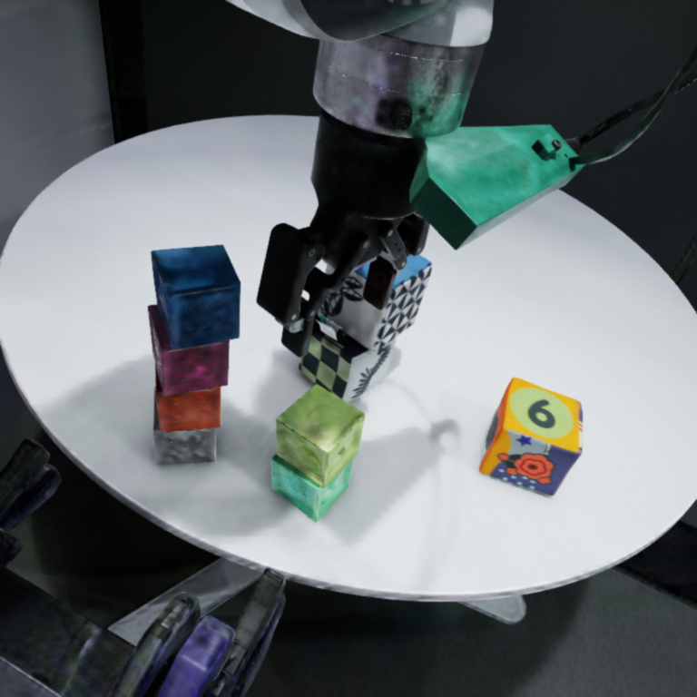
Query: What's the distance to the orange plush block at (x=544, y=429) from the camera position? Round it.
Result: about 57 cm
Query: camera to pixel (x=240, y=159) distance pls
Round it.
Result: about 102 cm
Query: Tell me the distance from the viewpoint to the yellow green block at (x=316, y=441). Round it.
Result: about 48 cm
Query: How far back from the lens is the blue block at (x=213, y=289)? Round it.
Result: about 43 cm
Query: Give the 3D distance separating pixel (x=136, y=140) and the orange plush block at (x=544, y=429). Round it.
Result: about 82 cm
Query: At what distance from the camera does the magenta block at (x=197, y=363) appear? Round it.
Result: about 48 cm
